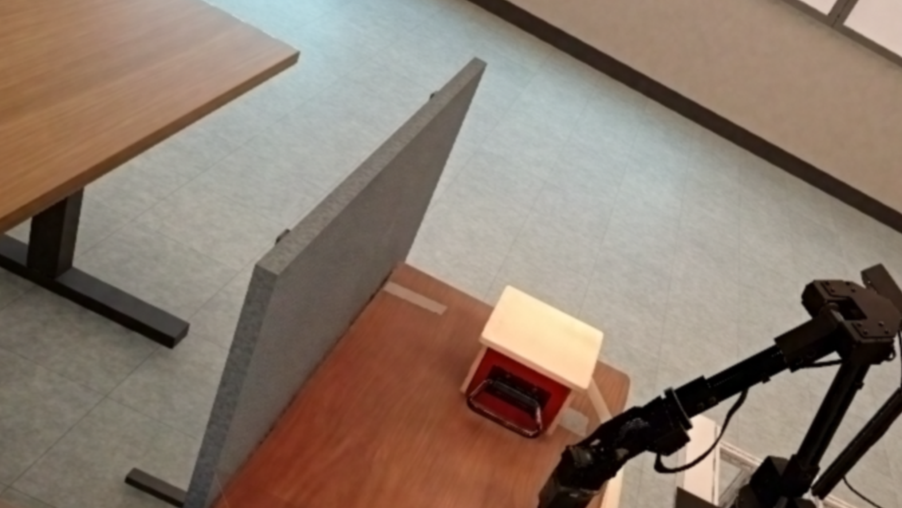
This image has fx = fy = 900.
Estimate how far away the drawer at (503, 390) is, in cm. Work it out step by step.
True span: about 11.6 cm
Edges: (474, 375), (553, 416)
Apparent span = sqrt((553 - 474)^2 + (416 - 375)^2) = 89 px
Distance from the camera = focal length * true span / apparent span = 900 * 11.6 / 89 = 117.3 cm
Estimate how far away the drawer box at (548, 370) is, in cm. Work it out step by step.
True span: about 15.1 cm
Edges: (480, 336), (586, 389)
Apparent span = sqrt((586 - 480)^2 + (389 - 336)^2) = 119 px
Distance from the camera = focal length * true span / apparent span = 900 * 15.1 / 119 = 114.2 cm
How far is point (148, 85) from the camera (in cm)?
141.8
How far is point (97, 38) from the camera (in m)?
1.46
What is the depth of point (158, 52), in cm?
151.1
